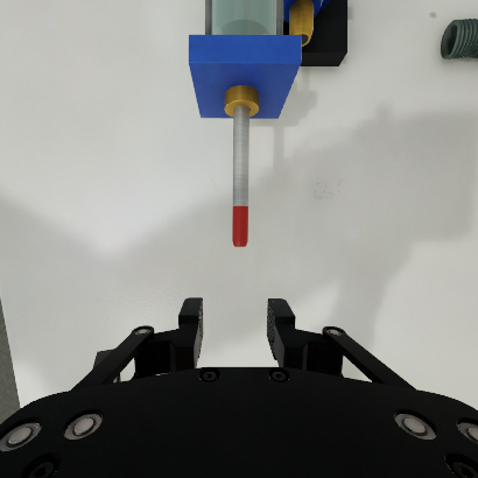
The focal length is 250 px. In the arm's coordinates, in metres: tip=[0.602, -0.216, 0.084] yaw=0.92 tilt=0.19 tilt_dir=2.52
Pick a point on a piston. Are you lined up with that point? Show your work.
Piston: at (238, 217)
Spot straight below the gripper: (231, 284)
Offset right in the picture ≈ 0.003 m
Offset up in the picture ≈ 0.047 m
Picture right, in the arm's axes = (cos(yaw), sin(yaw)) = (cos(0.92), sin(0.92)) = (0.606, 0.796)
Picture up, in the arm's axes = (-sin(yaw), cos(yaw)) = (-0.796, 0.606)
Move = offset right · picture right + offset up · picture up = 0.003 · (0.606, 0.796) + 0.047 · (-0.796, 0.606) = (-0.036, 0.031) m
Target = tip + move = (0.602, -0.216) + (-0.036, 0.031) = (0.566, -0.185) m
Length of the move = √((-0.036)² + 0.031²) = 0.048 m
Lined up (within 0.02 m)? 0.048 ≥ 0.02, so no
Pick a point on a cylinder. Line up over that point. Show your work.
Cylinder: at (254, 68)
Spot straight below the gripper: (231, 284)
Offset right in the picture ≈ 0.008 m
Offset up in the picture ≈ 0.108 m
Picture right, in the arm's axes = (cos(yaw), sin(yaw)) = (cos(0.92), sin(0.92)) = (0.606, 0.796)
Picture up, in the arm's axes = (-sin(yaw), cos(yaw)) = (-0.796, 0.606)
Move = offset right · picture right + offset up · picture up = 0.008 · (0.606, 0.796) + 0.108 · (-0.796, 0.606) = (-0.081, 0.072) m
Target = tip + move = (0.602, -0.216) + (-0.081, 0.072) = (0.521, -0.144) m
Length of the move = √((-0.081)² + 0.072²) = 0.108 m
Lined up to begin with (within 0.02 m)? 0.108 ≥ 0.02, so no
